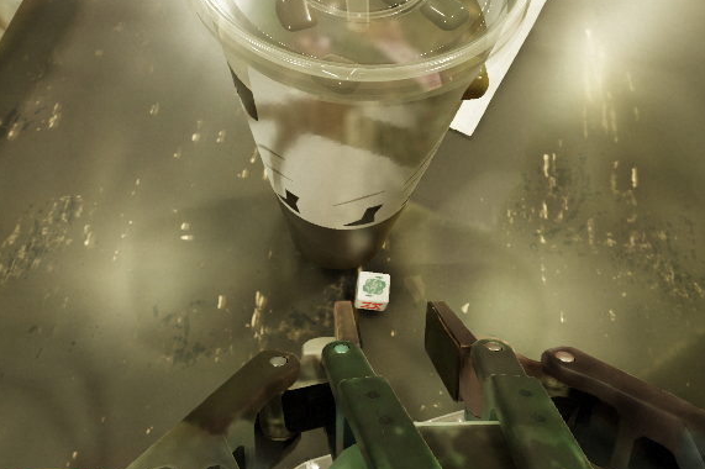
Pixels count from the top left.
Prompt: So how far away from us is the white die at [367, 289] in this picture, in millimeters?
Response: 222

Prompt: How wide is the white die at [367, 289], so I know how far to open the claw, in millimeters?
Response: 16

